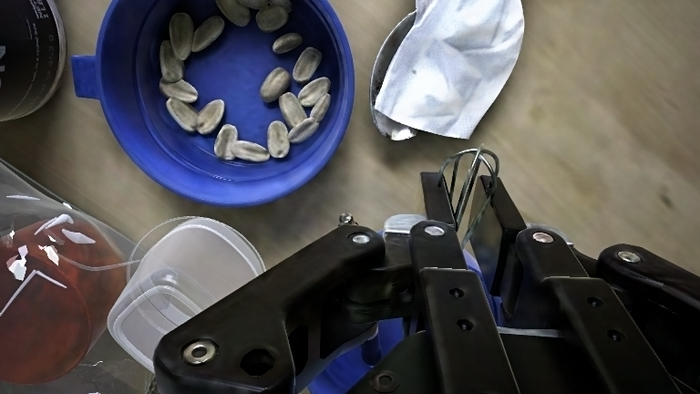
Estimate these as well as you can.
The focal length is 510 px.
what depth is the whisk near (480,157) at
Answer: Around 142 mm.
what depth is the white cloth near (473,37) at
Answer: Around 225 mm.
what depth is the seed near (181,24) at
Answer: Around 242 mm.
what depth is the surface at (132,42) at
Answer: Around 230 mm.
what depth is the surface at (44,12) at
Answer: Around 238 mm.
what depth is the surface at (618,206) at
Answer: Around 276 mm.
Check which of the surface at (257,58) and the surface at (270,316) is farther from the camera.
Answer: The surface at (257,58) is deeper.
